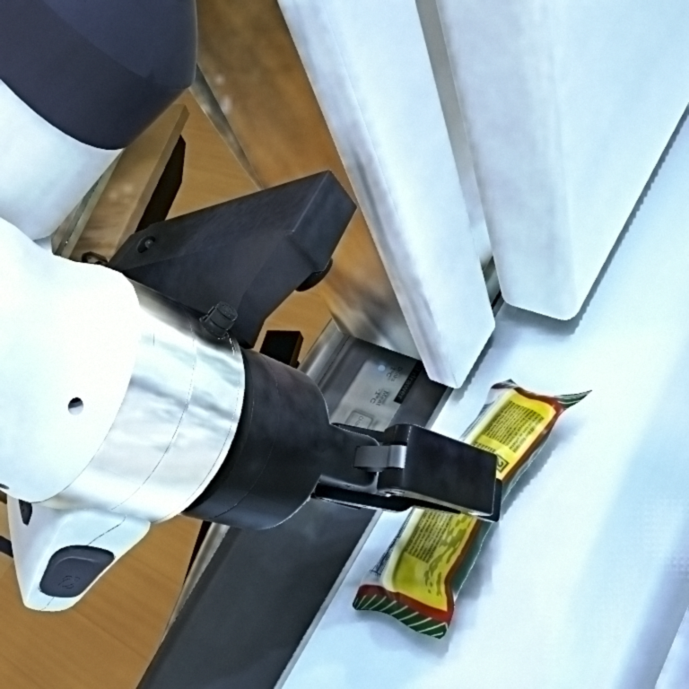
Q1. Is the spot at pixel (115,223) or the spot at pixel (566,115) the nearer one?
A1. Of the spot at pixel (115,223) and the spot at pixel (566,115), the shallower in depth is the spot at pixel (566,115).

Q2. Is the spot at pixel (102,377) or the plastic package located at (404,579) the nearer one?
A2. Of the spot at pixel (102,377) and the plastic package located at (404,579), the shallower in depth is the spot at pixel (102,377).

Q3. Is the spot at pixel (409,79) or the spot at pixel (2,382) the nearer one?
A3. Of the spot at pixel (409,79) and the spot at pixel (2,382), the shallower in depth is the spot at pixel (2,382).

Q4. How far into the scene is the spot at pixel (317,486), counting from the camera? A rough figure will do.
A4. From where the picture was taken, the spot at pixel (317,486) is about 35 cm away.

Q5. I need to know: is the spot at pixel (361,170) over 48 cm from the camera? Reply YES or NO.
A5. NO

